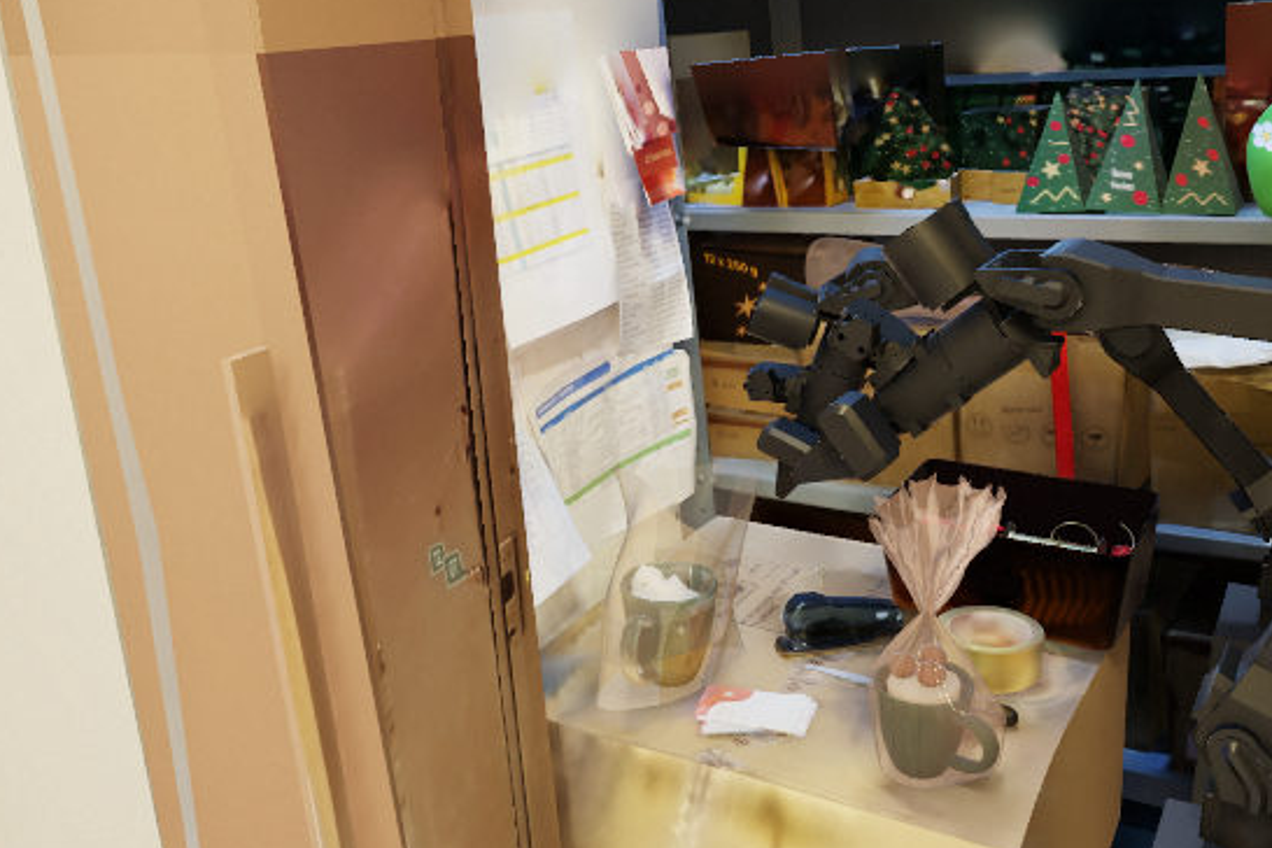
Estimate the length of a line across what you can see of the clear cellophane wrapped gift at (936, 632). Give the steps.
Real span ≈ 25.7 cm
Edge pixels: (936, 482), (936, 787)
Apparent span = 787 - 482 = 305 px
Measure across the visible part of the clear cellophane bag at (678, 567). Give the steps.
Real span ≈ 22.8 cm
Edge pixels: (667, 703), (687, 466)
Apparent span = sqrt((687 - 667)^2 + (703 - 466)^2) = 238 px
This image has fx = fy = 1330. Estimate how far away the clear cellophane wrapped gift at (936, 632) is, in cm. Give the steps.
Distance = focal length * real span / apparent span = 1330 * 25.7 / 305 = 112.1 cm
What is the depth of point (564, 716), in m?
1.265
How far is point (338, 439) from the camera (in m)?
0.875
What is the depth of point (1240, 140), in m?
1.638
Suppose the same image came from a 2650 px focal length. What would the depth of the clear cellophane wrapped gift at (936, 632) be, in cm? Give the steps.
Distance = focal length * real span / apparent span = 2650 * 25.7 / 305 = 223.3 cm
